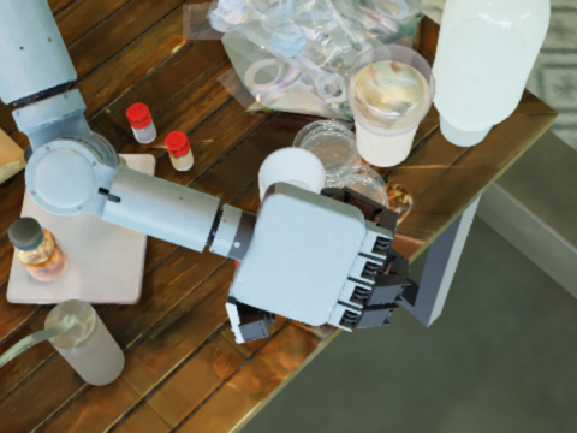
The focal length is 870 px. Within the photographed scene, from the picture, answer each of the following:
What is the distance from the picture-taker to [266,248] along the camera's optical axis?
0.734 meters

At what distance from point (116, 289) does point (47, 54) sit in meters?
0.308

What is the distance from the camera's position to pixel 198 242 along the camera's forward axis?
0.724 meters

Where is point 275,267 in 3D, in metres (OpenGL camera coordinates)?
(-0.011, -0.043, -0.741)

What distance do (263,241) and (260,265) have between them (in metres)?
0.023

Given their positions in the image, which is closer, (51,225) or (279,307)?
(279,307)

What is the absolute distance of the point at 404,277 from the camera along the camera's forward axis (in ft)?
2.625

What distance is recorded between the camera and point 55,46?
2.407 ft

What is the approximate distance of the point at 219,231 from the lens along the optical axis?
72.3cm

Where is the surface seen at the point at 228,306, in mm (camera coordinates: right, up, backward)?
(-51, -77, -749)

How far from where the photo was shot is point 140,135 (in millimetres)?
1029

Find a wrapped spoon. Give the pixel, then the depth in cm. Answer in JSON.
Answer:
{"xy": [317, 85], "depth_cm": 104.9}

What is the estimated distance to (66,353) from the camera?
81.9cm

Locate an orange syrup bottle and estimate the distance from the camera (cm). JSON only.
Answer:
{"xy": [51, 254], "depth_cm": 91.3}

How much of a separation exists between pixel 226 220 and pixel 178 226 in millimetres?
40

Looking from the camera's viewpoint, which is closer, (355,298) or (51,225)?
(355,298)

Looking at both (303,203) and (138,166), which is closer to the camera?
(303,203)

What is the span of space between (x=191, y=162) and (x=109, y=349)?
25.6 cm

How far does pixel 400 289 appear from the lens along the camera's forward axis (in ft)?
2.600
